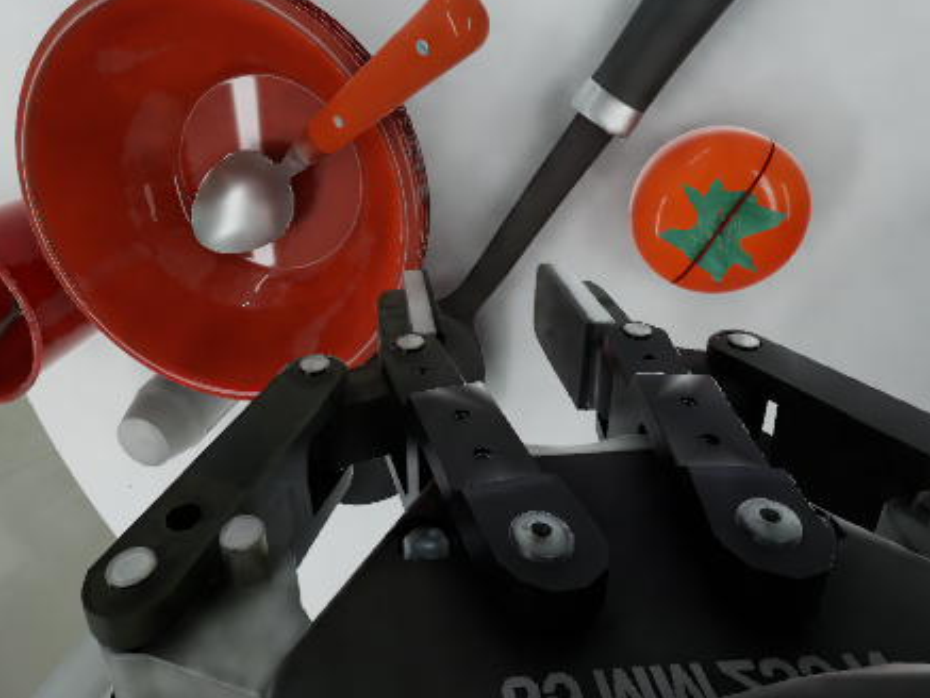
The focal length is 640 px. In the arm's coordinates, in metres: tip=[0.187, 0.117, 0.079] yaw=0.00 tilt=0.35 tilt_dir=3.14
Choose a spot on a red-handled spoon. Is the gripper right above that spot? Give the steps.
Red-handled spoon: at (247, 209)
Where the gripper would land: (517, 204)
Gap right in the picture ≈ -0.120 m
Gap up in the picture ≈ -0.012 m
Picture right, in the arm's axes = (cos(yaw), sin(yaw)) = (cos(0.00), sin(0.00)) = (1.000, 0.000)
Picture up, in the arm's axes = (-sin(yaw), cos(yaw)) = (0.000, 1.000)
Move = gap right * picture right + gap up * picture up = -0.120 * (1.000, 0.000) + (-0.012) * (0.000, 1.000) = (-0.120, -0.012) m
New position = tip + move = (0.187, 0.117) + (-0.120, -0.012) = (0.067, 0.105) m
Length of the move = sqrt((-0.120)^2 + (-0.012)^2) = 0.121 m
Lined up (within 0.02 m)? 0.121 >= 0.02, so no
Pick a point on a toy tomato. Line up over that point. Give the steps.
Toy tomato: at (775, 226)
Where the gripper would land: (517, 204)
Gap right in the picture ≈ 0.087 m
Gap up in the picture ≈ 0.001 m
Picture right, in the arm's axes = (cos(yaw), sin(yaw)) = (cos(0.00), sin(0.00)) = (1.000, 0.000)
Picture up, in the arm's axes = (-sin(yaw), cos(yaw)) = (0.000, 1.000)
Move = gap right * picture right + gap up * picture up = 0.087 * (1.000, 0.000) + 0.001 * (0.000, 1.000) = (0.087, 0.001) m
New position = tip + move = (0.187, 0.117) + (0.087, 0.001) = (0.274, 0.118) m
Length of the move = sqrt(0.087^2 + 0.001^2) = 0.087 m
Already lined up (within 0.02 m)? 0.087 >= 0.02, so no
